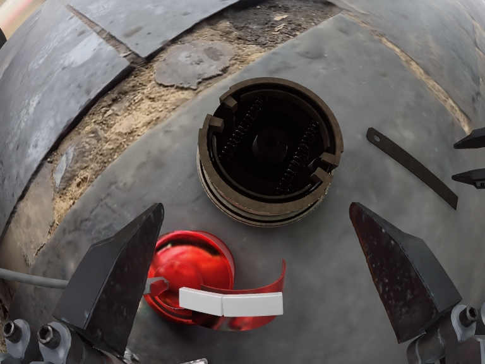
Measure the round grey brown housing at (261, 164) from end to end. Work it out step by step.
Physical span ≈ 14.5 cm
Endpoints: (234, 219), (301, 84)
Span in the image = √((301 − 234)² + (219 − 84)²) = 151 px
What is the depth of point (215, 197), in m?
0.209
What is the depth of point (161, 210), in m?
0.084
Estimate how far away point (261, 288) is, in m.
0.146
